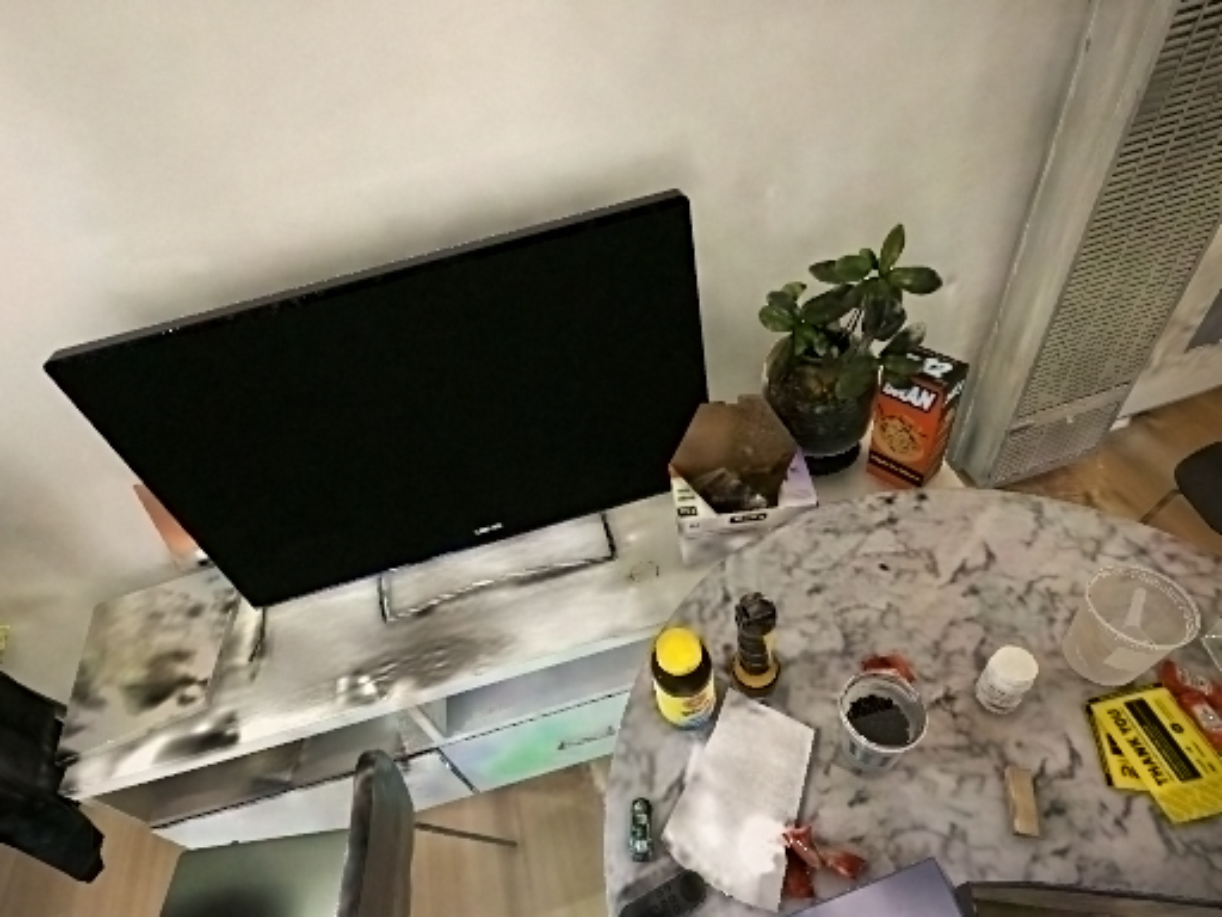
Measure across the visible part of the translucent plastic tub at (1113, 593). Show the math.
True size ~ 16.1 cm
Endpoints: (1110, 685), (1156, 570)
Size in pixels = sqrt((1156 - 1110)**2 + (685 - 570)**2) = 124 px
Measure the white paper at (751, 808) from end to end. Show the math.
True size ~ 22.6 cm
Endpoints: (713, 885), (795, 721)
Size in pixels = sqrt((795 - 713)**2 + (885 - 721)**2) = 183 px
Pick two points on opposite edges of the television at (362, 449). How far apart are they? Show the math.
True size ~ 94.3 cm
Endpoints: (160, 503), (703, 360)
Size in pixels = sqrt((703 - 160)**2 + (503 - 360)**2) = 562 px
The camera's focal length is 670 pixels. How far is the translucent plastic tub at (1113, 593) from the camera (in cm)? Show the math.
Depth = focal length * true size / size in pixels = 670 * 16.1 / 124 = 87.0 cm
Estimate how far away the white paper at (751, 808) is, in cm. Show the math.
Depth = focal length * true size / size in pixels = 670 * 22.6 / 183 = 82.7 cm
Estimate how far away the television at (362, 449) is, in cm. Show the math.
Depth = focal length * true size / size in pixels = 670 * 94.3 / 562 = 112.4 cm
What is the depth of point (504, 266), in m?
0.987
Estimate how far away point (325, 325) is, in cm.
98.4
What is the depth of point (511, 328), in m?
1.052
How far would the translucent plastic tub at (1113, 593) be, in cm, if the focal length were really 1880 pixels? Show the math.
Depth = focal length * true size / size in pixels = 1880 * 16.1 / 124 = 244.1 cm
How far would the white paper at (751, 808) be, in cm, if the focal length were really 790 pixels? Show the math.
Depth = focal length * true size / size in pixels = 790 * 22.6 / 183 = 97.6 cm
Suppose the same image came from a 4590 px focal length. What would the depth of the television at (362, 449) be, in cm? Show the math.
Depth = focal length * true size / size in pixels = 4590 * 94.3 / 562 = 770.2 cm
